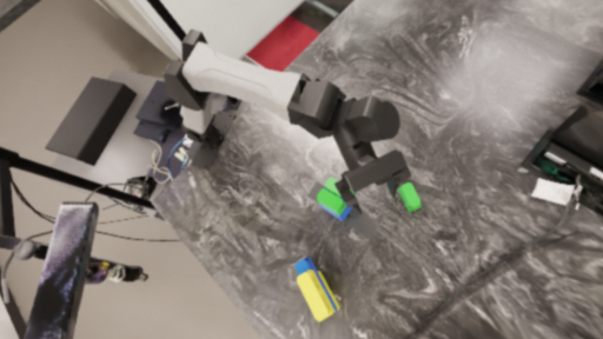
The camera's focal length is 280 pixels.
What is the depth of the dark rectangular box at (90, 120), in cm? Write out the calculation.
Real span ≈ 37.9 cm
Endpoints: (69, 157), (114, 81)
Span in pixels = √((114 - 69)² + (157 - 81)²) = 88 px
Depth = focal length × real span / span in pixels = 280 × 37.9 / 88 = 120.6 cm
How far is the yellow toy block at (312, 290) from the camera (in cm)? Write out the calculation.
Real span ≈ 9.4 cm
Endpoints: (303, 272), (326, 317)
Span in pixels = √((326 - 303)² + (317 - 272)²) = 51 px
Depth = focal length × real span / span in pixels = 280 × 9.4 / 51 = 51.6 cm
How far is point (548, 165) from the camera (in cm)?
71.2
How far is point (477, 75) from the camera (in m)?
0.794
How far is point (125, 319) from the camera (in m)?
1.736
